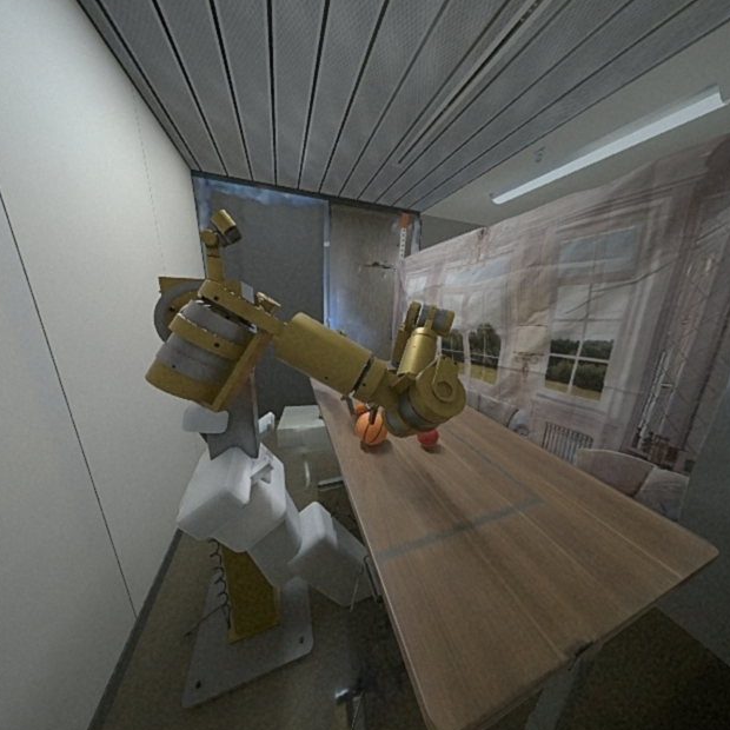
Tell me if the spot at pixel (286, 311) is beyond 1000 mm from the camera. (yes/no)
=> yes
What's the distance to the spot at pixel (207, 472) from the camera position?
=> around 719 mm
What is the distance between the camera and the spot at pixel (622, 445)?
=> around 673 mm
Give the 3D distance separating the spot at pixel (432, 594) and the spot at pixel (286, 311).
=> around 2526 mm
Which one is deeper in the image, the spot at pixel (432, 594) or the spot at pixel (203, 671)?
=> the spot at pixel (203, 671)
